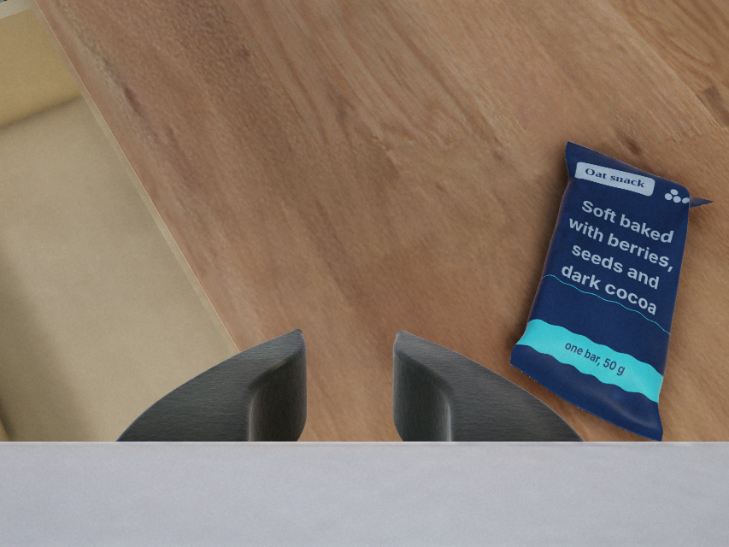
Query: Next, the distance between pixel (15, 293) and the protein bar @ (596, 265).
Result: 36.1 cm
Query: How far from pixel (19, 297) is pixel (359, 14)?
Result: 28.4 cm
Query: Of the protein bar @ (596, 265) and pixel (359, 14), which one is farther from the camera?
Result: pixel (359, 14)
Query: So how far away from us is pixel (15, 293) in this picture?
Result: 46.2 cm
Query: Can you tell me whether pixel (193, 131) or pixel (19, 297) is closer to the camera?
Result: pixel (193, 131)
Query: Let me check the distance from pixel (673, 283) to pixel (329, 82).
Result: 17.0 cm
